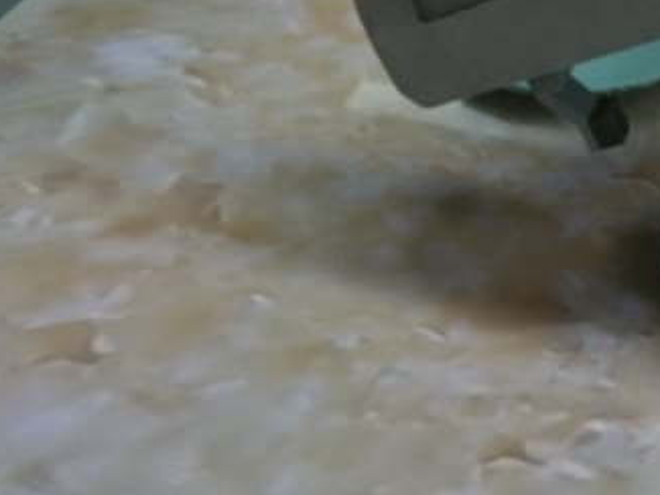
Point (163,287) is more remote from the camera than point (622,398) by eighty millimetres.
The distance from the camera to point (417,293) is four hundred seventy-six millimetres.
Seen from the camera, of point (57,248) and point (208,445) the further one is point (57,248).
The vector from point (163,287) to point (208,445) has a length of one hundred millimetres.
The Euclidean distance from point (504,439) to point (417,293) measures ninety millimetres.
